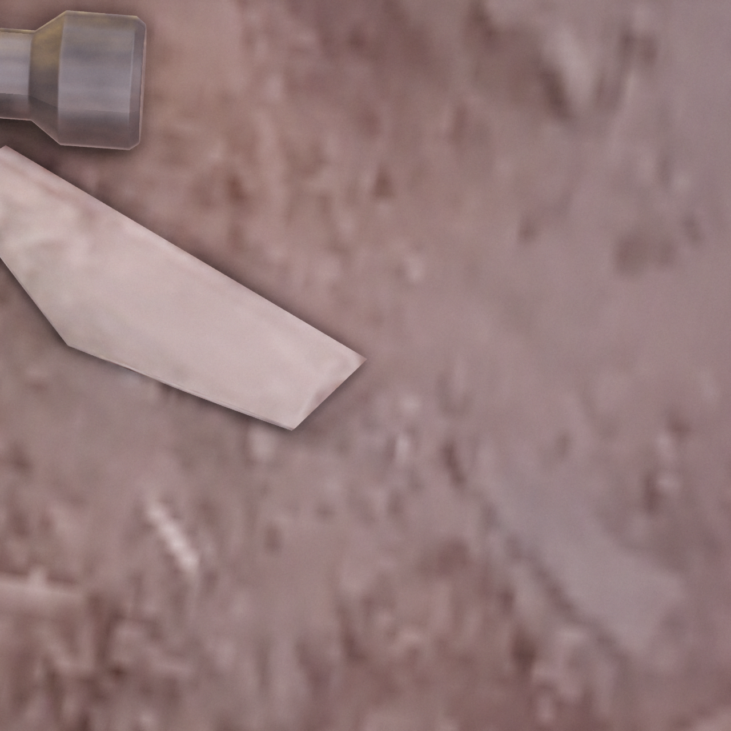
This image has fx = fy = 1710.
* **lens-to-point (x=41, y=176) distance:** 350 millimetres
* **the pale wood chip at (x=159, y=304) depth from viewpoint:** 348 millimetres
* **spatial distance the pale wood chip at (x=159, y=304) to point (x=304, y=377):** 33 millimetres
